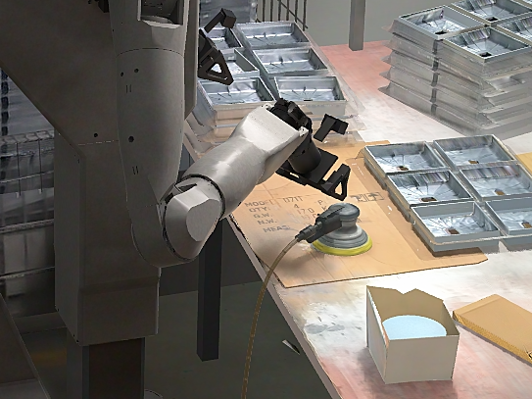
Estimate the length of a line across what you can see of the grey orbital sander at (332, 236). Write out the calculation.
Real span: about 8.8 cm
Opposite edges: (322, 212), (340, 255)
Span in pixels = sqrt((340 - 322)^2 + (255 - 212)^2) = 47 px
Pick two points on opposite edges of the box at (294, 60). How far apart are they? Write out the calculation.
Real span: about 13.8 cm
Opposite edges: (258, 63), (321, 59)
Span in pixels = sqrt((321 - 258)^2 + (63 - 59)^2) = 63 px
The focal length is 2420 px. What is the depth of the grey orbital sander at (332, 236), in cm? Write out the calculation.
Distance from the camera = focal length * real span / span in pixels = 2420 * 8.8 / 47 = 453.1 cm
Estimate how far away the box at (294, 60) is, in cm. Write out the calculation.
Distance from the camera = focal length * real span / span in pixels = 2420 * 13.8 / 63 = 530.1 cm
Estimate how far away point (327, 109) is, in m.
4.910
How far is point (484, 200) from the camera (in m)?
4.683
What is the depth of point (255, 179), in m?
4.145
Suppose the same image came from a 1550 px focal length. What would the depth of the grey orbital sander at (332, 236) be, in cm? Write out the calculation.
Distance from the camera = focal length * real span / span in pixels = 1550 * 8.8 / 47 = 290.2 cm
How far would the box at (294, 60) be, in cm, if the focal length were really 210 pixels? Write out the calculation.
Distance from the camera = focal length * real span / span in pixels = 210 * 13.8 / 63 = 46.0 cm
